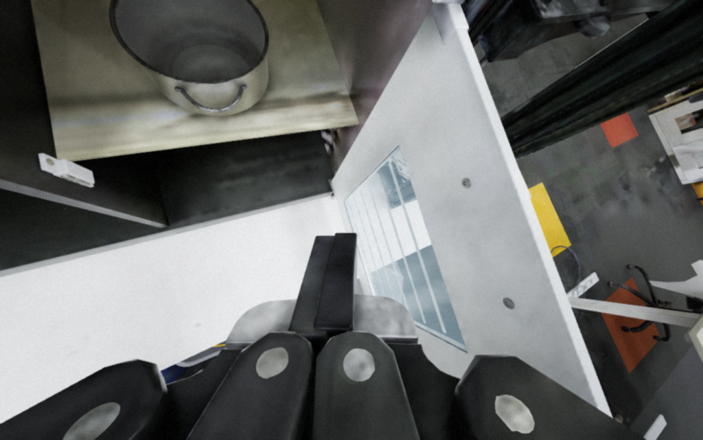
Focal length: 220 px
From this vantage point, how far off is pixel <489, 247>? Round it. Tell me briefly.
The range from the camera to pixel <489, 247> is 14 cm.

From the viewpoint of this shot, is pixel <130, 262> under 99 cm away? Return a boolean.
True

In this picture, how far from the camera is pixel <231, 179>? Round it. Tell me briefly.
Pixel <231, 179> appears at a camera distance of 40 cm.

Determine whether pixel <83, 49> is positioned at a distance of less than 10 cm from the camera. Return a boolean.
False

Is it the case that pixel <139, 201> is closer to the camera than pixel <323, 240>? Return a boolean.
False

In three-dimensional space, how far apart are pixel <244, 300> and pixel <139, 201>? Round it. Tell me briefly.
Between pixel <244, 300> and pixel <139, 201>, the distance is 24 cm.

